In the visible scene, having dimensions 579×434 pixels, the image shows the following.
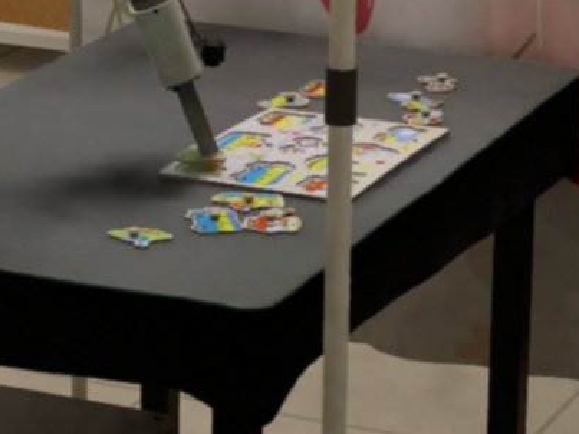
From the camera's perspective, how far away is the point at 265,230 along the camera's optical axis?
10.107 ft

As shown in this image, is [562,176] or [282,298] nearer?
[282,298]

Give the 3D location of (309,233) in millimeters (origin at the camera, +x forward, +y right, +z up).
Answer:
(3084, 20, -17)

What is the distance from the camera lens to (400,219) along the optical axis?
3.17 m

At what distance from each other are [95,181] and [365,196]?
11.43 inches

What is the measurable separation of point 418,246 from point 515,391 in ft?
1.97

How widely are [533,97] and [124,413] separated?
0.68m

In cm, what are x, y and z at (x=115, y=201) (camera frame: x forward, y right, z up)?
(317.7, -18.2, 1.6)

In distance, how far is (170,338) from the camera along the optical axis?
2.91m

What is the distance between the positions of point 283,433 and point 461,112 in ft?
3.79

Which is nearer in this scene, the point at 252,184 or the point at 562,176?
the point at 252,184

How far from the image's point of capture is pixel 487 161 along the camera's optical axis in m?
3.41

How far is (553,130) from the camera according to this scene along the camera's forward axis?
3626 millimetres

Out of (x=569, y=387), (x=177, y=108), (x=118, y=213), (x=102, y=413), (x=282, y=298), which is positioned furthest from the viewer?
(x=569, y=387)

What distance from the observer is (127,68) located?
3.69m

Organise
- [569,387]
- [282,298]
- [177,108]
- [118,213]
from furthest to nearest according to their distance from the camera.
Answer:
[569,387]
[177,108]
[118,213]
[282,298]

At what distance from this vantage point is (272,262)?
299.5 centimetres

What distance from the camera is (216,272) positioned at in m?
2.96

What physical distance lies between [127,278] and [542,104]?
80.1 cm

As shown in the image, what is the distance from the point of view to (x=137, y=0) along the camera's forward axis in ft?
10.42

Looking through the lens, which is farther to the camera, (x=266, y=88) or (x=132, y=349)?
(x=266, y=88)

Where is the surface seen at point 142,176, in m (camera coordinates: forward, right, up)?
(3.267, -0.158, 0.044)

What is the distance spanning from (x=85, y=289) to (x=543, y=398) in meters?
1.90
